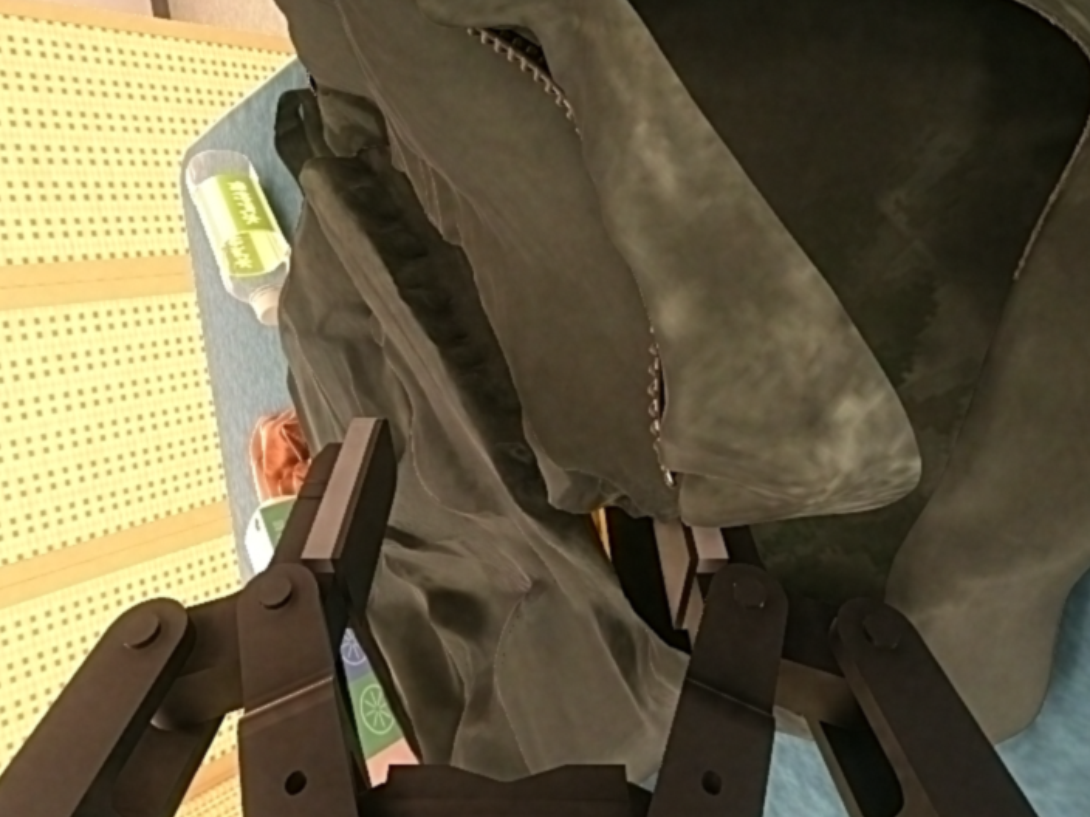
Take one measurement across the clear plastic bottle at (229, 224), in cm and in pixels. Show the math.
Actual span ≈ 5.4 cm
Edge pixels: (207, 235), (269, 207)
Span in pixels = √((269 - 207)² + (235 - 207)²) = 68 px
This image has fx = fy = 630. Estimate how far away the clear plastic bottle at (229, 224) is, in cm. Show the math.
Distance from the camera = focal length × actual span / span in pixels = 630 × 5.4 / 68 = 50.0 cm
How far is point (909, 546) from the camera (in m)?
0.154
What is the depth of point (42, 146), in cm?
101.8
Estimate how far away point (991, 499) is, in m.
0.143
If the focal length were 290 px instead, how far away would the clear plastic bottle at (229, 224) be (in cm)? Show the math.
Distance from the camera = focal length × actual span / span in pixels = 290 × 5.4 / 68 = 23.0 cm
